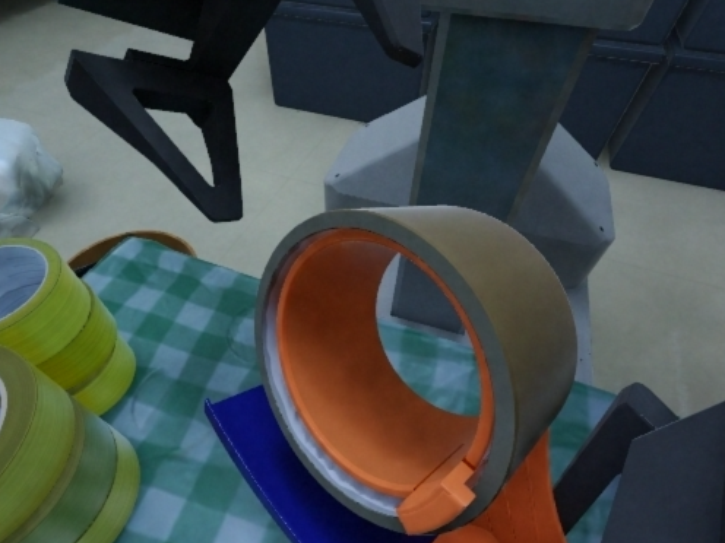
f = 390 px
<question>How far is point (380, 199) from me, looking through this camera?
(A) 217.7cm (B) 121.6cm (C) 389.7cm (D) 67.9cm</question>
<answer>D</answer>
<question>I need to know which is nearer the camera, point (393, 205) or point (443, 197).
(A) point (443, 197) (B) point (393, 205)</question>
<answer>A</answer>
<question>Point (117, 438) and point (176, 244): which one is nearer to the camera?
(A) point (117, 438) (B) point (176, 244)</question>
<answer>A</answer>
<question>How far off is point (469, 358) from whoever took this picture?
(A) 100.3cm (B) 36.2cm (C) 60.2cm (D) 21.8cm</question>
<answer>B</answer>
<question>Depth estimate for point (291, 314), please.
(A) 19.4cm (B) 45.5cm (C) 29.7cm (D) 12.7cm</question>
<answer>D</answer>
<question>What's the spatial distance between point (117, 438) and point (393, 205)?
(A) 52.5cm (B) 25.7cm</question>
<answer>A</answer>
